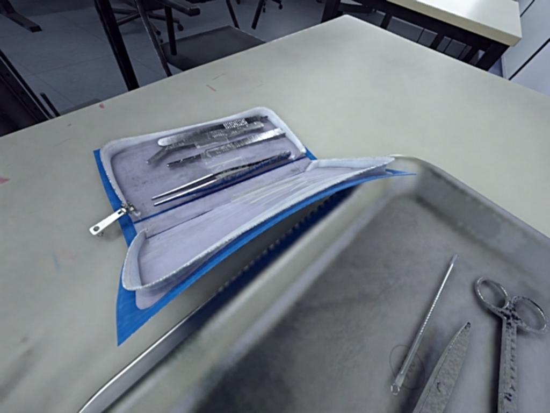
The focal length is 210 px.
the surgical instrument pack at (154,268) vs the surface at (156,177) farther: The surface at (156,177)
depth of the scissors at (504,396): 11.6 cm
distance from camera to the surface at (172,266): 9.0 cm
dist the surgical instrument pack at (154,268) to the straight tweezers at (205,183): 8.3 cm
camera depth of the dissecting needle at (425,325): 13.2 cm
relative depth the surface at (220,125) wrt the straight tweezers at (205,183): 4.2 cm
